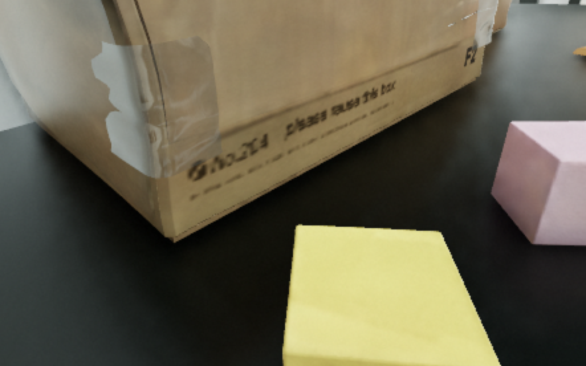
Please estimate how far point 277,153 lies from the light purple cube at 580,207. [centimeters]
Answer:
Roughly 10.9 centimetres
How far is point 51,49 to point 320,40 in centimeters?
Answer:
Roughly 11.2 centimetres
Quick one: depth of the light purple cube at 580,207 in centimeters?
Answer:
Roughly 13.4 centimetres
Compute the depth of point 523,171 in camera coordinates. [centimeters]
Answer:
Roughly 14.6 centimetres
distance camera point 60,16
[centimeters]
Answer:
Roughly 12.2 centimetres
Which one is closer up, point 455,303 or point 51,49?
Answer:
Point 455,303
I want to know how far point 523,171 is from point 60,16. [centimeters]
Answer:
Roughly 17.8 centimetres
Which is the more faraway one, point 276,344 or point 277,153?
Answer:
Point 277,153
